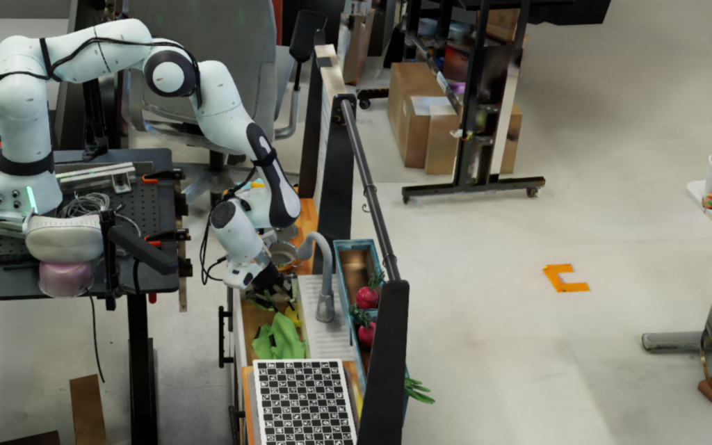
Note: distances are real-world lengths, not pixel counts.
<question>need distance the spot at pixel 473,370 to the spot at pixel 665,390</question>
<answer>roughly 1.9 ft</answer>
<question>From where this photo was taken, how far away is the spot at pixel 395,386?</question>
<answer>roughly 7.5 ft</answer>
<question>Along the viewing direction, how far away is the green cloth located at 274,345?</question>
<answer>roughly 9.3 ft</answer>
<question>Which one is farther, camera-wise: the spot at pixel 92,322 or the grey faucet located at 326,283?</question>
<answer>the spot at pixel 92,322</answer>
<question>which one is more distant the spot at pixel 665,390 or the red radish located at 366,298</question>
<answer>the spot at pixel 665,390</answer>
